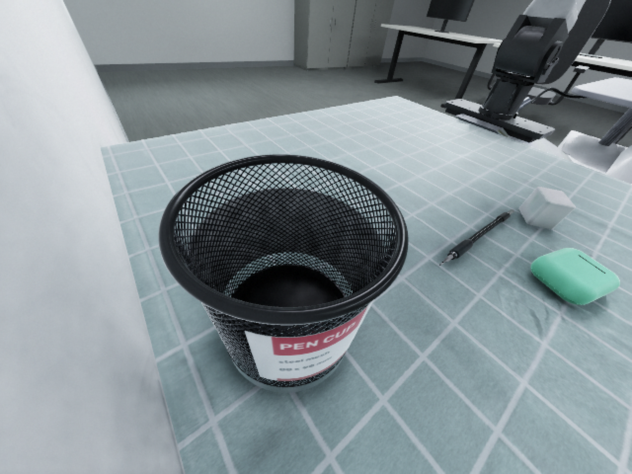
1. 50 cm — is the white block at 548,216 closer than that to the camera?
yes
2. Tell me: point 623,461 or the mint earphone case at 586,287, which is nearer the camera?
point 623,461
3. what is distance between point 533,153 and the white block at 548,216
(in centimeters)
23.7 cm
